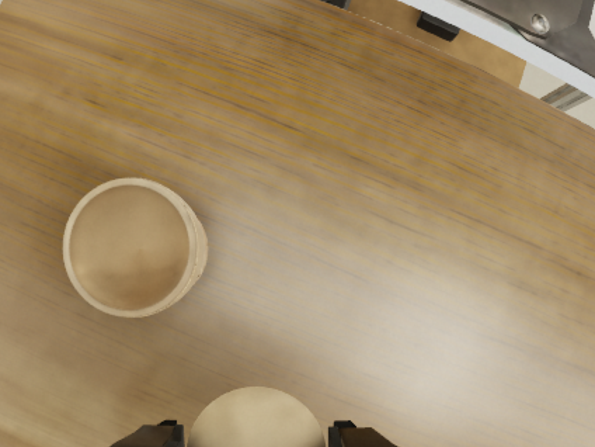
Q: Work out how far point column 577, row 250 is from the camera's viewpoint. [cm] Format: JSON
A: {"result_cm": 25.2}
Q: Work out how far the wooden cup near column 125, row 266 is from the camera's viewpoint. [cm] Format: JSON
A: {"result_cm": 20.4}
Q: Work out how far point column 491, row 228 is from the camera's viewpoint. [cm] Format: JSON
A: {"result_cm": 25.0}
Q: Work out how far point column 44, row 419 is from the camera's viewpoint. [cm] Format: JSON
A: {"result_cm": 23.6}
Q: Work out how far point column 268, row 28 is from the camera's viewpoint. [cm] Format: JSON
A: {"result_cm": 25.1}
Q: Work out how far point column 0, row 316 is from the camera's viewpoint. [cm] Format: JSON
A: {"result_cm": 23.8}
